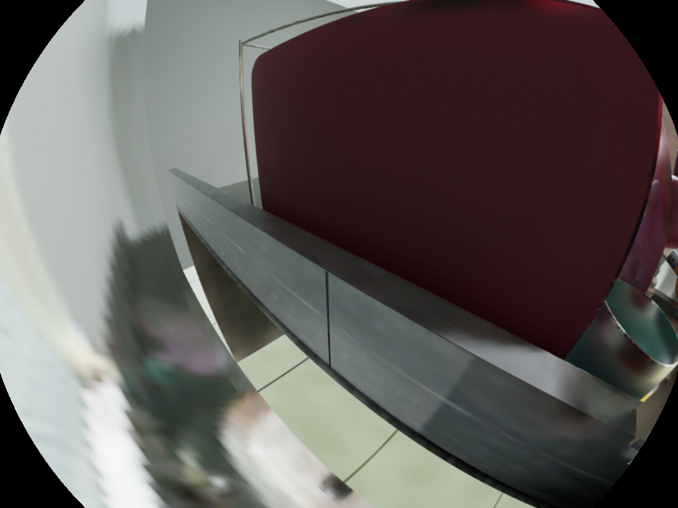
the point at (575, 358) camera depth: 0.101m
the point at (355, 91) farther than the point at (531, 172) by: 0.050m
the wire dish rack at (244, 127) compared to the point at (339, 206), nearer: the point at (339, 206)
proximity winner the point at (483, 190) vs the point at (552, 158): the point at (552, 158)
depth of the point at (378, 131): 0.135m
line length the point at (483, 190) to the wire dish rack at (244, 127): 0.308m
